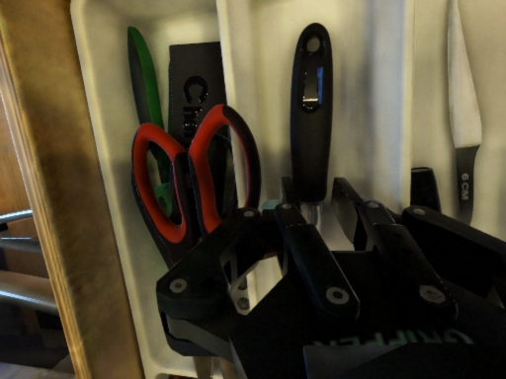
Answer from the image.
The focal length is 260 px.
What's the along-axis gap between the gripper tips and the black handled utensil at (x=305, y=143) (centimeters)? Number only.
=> 1.1
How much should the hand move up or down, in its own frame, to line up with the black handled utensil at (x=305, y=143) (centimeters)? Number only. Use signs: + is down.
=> -2.9
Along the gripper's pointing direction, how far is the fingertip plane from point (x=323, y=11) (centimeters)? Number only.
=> 4.7
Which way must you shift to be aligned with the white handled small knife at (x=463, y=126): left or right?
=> right
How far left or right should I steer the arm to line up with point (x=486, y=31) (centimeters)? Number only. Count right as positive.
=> 9.8
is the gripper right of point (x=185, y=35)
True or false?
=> True
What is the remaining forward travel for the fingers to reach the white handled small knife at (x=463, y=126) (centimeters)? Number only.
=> 0.5
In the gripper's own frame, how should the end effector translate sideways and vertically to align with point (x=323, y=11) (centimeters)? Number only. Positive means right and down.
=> 0.7, -10.7
